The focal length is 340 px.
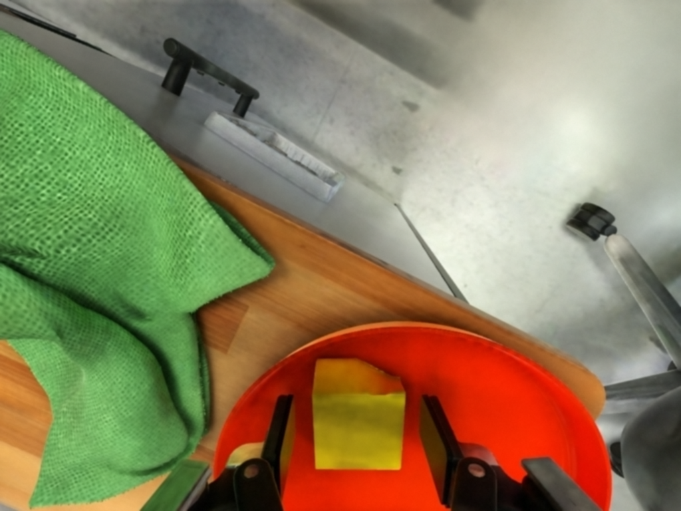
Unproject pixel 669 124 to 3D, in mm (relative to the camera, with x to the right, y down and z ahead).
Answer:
(620, -248, 634)

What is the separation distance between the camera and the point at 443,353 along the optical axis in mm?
156

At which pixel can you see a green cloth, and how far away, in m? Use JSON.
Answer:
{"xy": [98, 231], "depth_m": 0.128}

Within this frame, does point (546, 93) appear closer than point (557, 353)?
No

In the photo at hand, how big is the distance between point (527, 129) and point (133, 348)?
2.426 feet

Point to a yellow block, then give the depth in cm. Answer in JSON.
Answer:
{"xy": [361, 409], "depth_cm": 14.5}

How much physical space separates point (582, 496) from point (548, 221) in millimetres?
720

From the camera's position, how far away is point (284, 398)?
0.148 metres

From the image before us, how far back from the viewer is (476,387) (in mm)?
160

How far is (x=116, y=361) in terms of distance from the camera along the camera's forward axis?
137mm

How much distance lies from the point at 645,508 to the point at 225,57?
0.857 meters

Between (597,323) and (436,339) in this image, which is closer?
(436,339)

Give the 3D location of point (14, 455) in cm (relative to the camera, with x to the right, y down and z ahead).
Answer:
(-19.2, 11.7, 19.8)

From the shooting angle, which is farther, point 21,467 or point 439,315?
point 21,467

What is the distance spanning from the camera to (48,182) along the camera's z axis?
12.7cm

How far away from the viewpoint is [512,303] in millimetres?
754

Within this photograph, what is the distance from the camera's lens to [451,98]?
2.130 ft

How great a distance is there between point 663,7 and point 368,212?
70.4 cm

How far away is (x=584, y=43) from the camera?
23.97 inches
